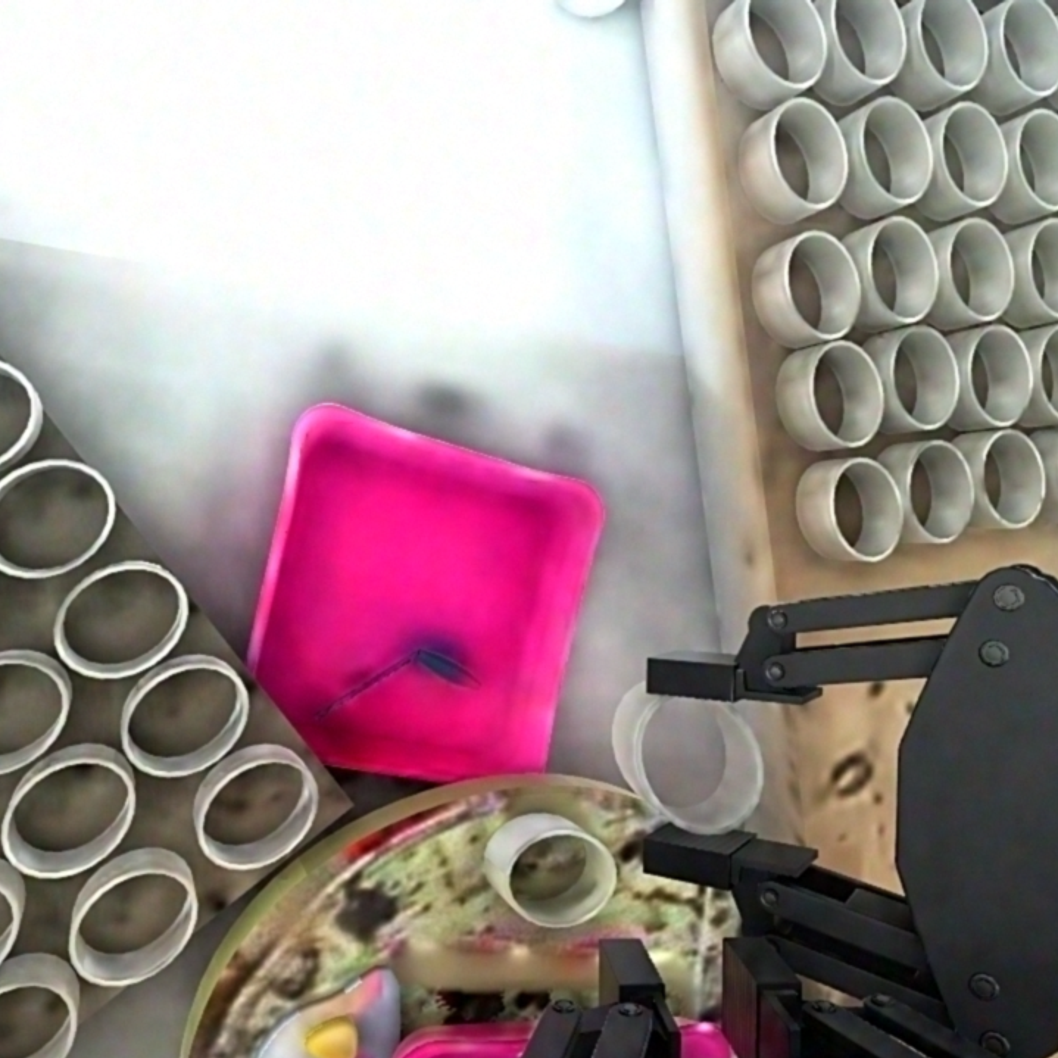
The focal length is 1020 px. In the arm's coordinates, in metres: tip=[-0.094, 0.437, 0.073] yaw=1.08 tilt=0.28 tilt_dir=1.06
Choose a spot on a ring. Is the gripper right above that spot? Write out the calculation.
Ring: pixel (743, 767)
Spot straight below the gripper: (484, 821)
Error right in the image: about 0.035 m
Error up in the image: about 0.031 m
Image right, in the arm's axes = (cos(yaw), sin(yaw)) = (cos(1.08), sin(1.08)) = (0.471, 0.882)
Image up, in the arm's axes = (-sin(yaw), cos(yaw)) = (-0.882, 0.471)
Move = error right * image right + error up * image up = 0.035 * (0.471, 0.882) + 0.031 * (-0.882, 0.471) = (-0.011, 0.045) m
New position = tip + move = (-0.094, 0.437) + (-0.011, 0.045) = (-0.105, 0.482) m
Length of the move = sqrt((-0.011)^2 + 0.045^2) = 0.046 m
Lined up (within 0.02 m)? 0.046 >= 0.02, so no
